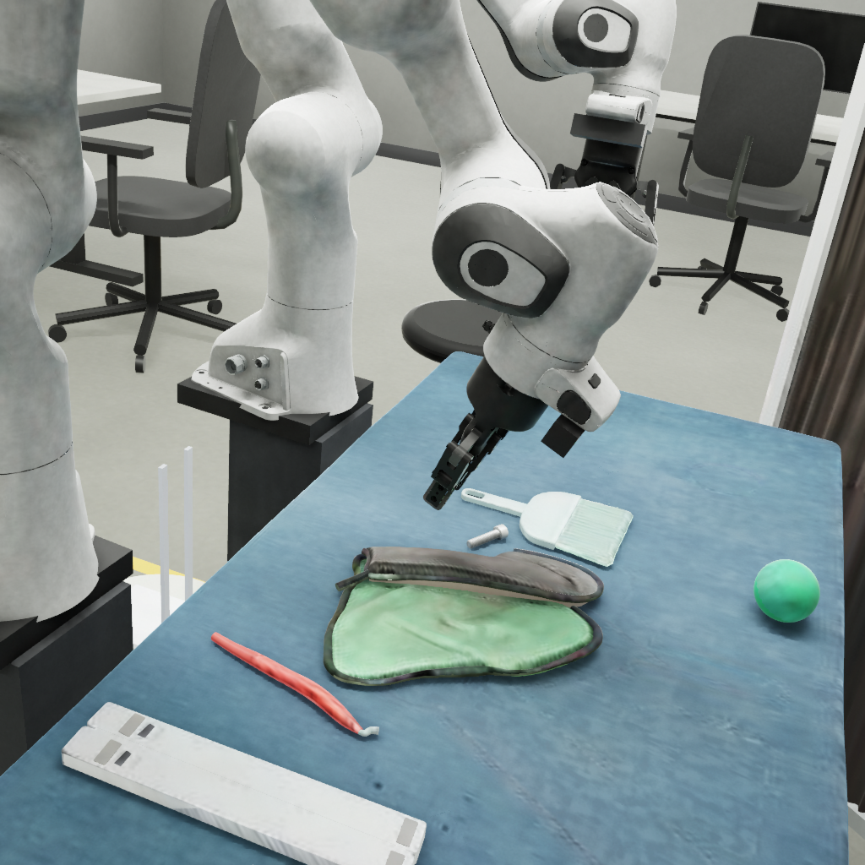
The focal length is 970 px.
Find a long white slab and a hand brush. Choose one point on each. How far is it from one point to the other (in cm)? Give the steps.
Long white slab: pixel (306, 827), depth ≈ 68.3 cm
Hand brush: pixel (566, 530), depth ≈ 108.4 cm
Difference in the image plane ≈ 29.2 cm
Depth difference = 108.4 − 68.3 = 40.1 cm
Distance = √(difference in the image plane² + depth difference²) = √(29.2² + 40.1²) = 49.6 cm
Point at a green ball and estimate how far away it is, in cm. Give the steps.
Pixel: (786, 599)
Edge pixels: (764, 613), (809, 568)
Apparent span = √((809 − 764)² + (613 − 568)²) = 64 px
True span ≈ 6.3 cm
Depth = focal length × true span ÷ apparent span = 970 × 6.3 ÷ 64 = 95.5 cm
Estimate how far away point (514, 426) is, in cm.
88.5
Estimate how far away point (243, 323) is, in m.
1.263
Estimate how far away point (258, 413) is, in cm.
122.9
